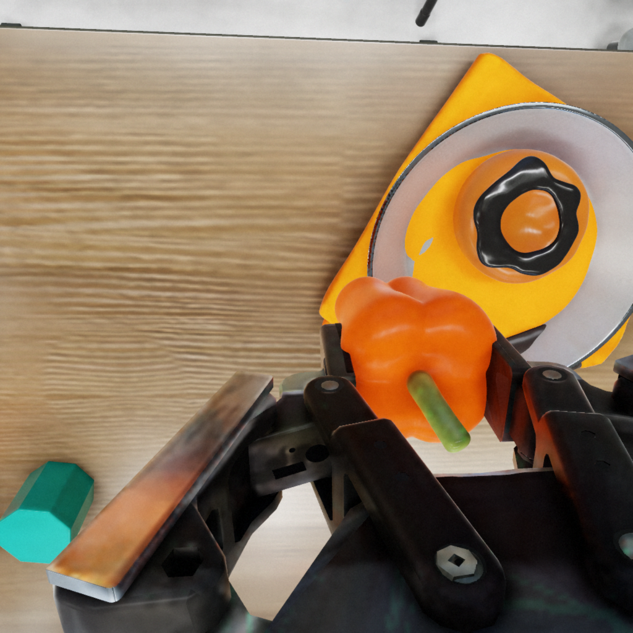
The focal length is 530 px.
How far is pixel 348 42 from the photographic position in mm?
238

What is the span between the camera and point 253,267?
0.276 meters

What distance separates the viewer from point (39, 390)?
0.296 metres

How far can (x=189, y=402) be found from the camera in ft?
1.002

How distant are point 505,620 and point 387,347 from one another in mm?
77

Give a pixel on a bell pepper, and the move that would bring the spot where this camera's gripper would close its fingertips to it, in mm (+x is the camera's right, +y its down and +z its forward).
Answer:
(407, 348), offset (-3, -1, -30)

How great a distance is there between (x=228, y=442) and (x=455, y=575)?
4.7 centimetres

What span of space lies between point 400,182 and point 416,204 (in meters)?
0.028

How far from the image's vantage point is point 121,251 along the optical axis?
0.269m

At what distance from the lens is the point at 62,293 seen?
275mm

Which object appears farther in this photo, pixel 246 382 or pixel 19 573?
pixel 19 573

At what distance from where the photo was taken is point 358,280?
7.02 inches

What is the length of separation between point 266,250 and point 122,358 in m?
0.101

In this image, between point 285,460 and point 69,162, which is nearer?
point 285,460

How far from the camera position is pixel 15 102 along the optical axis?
23.9 centimetres

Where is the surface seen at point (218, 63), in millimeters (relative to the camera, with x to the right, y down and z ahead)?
(-44, -114, 238)

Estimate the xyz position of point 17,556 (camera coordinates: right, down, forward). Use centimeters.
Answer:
(-16.4, 13.1, 28.9)

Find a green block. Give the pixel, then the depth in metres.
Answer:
[35, 537], 0.285 metres
